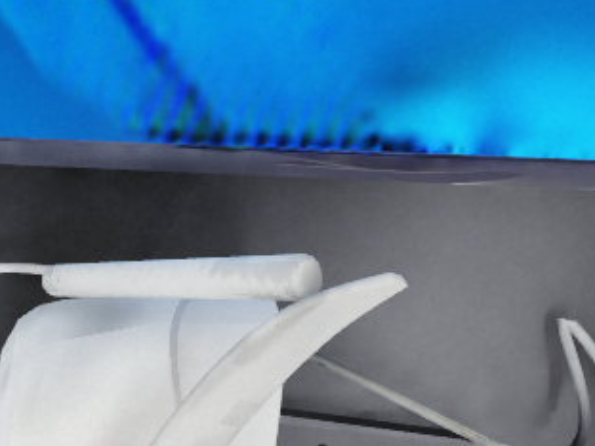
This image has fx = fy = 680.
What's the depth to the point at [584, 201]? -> approx. 30.3 cm
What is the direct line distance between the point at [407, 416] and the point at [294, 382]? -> approx. 4.9 cm
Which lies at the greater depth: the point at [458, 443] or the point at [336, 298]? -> the point at [458, 443]
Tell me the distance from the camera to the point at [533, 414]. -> approx. 30.1 cm
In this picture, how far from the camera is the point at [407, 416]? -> approx. 29.7 cm
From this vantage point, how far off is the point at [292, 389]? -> approx. 29.3 cm
